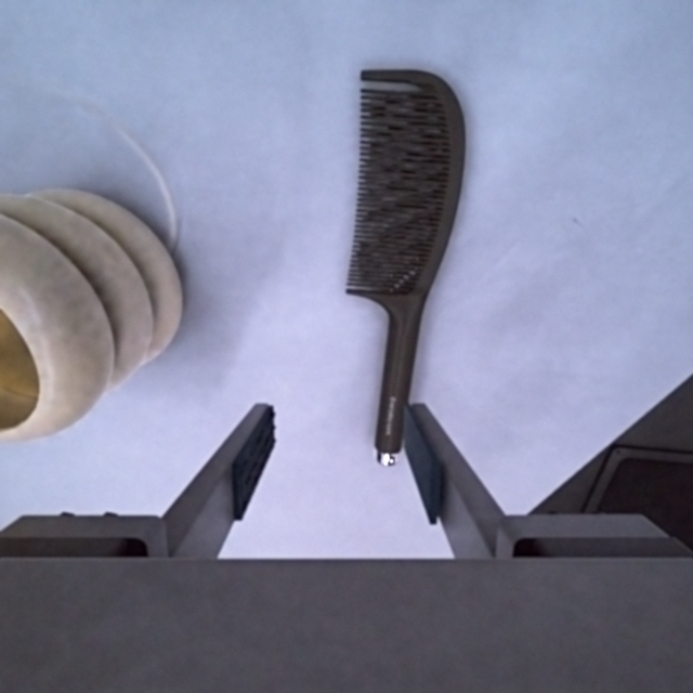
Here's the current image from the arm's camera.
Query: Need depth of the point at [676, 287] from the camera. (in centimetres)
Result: 20.1 centimeters.
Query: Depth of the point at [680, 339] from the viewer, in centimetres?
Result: 21.2 centimeters.
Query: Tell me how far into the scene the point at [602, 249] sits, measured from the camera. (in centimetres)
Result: 19.7 centimeters.
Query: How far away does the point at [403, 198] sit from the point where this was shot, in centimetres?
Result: 18.7 centimeters.
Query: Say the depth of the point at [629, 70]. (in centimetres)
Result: 16.4 centimeters.
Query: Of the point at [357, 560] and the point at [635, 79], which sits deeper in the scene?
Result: The point at [635, 79].
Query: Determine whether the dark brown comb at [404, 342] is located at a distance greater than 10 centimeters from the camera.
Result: Yes.
